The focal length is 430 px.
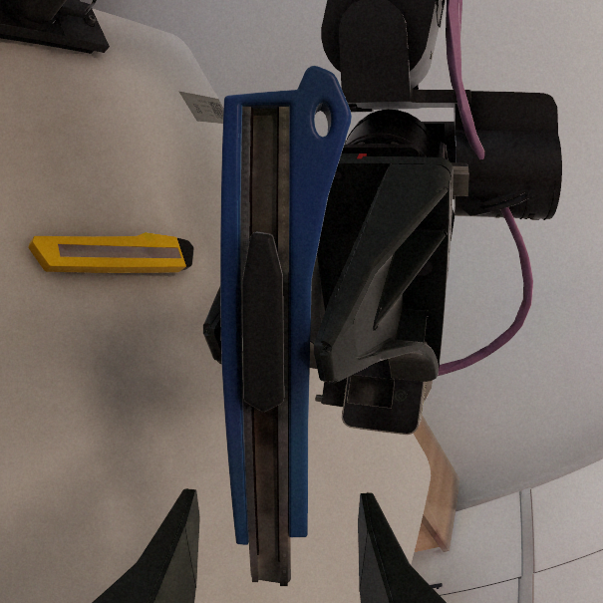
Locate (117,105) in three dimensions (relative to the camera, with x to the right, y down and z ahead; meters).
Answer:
(-0.193, -0.197, 0.388)

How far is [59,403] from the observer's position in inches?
9.22

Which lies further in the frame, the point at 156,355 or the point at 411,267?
the point at 156,355

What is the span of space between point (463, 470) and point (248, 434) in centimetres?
154.8

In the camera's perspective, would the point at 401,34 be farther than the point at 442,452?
No

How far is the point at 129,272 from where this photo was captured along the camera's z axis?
0.318 meters

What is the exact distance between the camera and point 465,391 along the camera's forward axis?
1311 mm

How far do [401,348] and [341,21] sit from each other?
0.163 metres

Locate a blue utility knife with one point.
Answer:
(273, 367)

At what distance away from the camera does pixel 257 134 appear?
0.274 feet

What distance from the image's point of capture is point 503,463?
134.1 cm

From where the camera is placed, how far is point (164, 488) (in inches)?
10.66

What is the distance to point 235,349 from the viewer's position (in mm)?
89

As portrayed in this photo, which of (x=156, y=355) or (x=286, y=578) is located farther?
(x=156, y=355)

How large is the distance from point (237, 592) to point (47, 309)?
0.241 metres

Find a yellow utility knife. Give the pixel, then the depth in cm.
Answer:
(167,256), 34.6 cm

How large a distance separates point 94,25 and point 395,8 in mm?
370

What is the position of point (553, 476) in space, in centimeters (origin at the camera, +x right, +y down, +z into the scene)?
(87.7, 65.6, 128.9)

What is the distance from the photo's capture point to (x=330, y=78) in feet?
0.257
